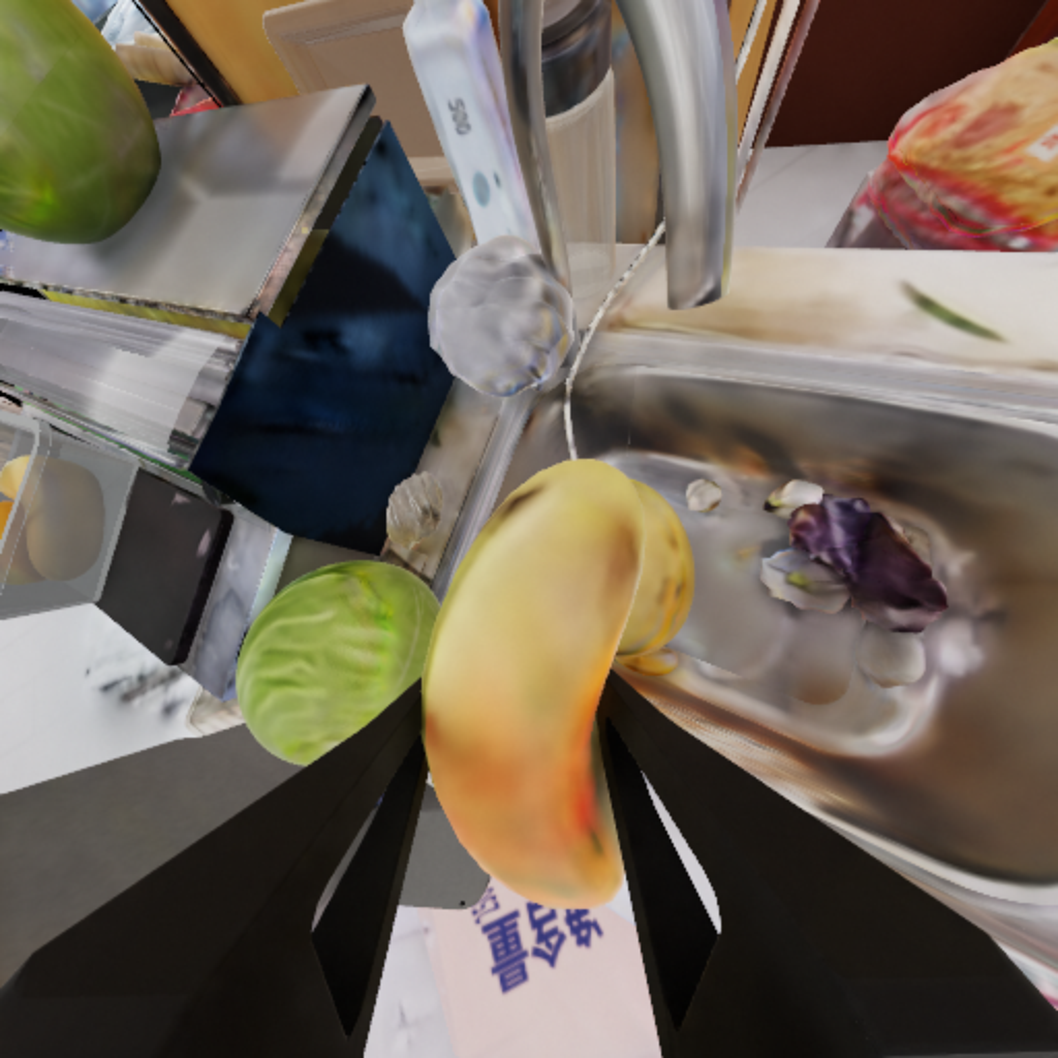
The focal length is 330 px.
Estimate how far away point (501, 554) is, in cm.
7.1
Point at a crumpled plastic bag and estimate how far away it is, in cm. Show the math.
Position in the image: (499, 319)
Opposite edges: (444, 362), (556, 281)
Size in the image = √((556 − 444)² + (362 − 281)²) = 138 px
Physical size ≈ 11.3 cm
Distance from the camera = focal length × physical size / size in the image = 330 × 11.3 / 138 = 27.0 cm
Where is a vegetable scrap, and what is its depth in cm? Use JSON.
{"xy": [794, 494], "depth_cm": 38.5}
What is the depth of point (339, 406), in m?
0.256
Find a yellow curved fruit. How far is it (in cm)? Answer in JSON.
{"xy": [521, 594], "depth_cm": 6.9}
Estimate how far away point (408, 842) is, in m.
0.078
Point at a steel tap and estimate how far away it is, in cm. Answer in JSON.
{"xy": [664, 50], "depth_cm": 7.4}
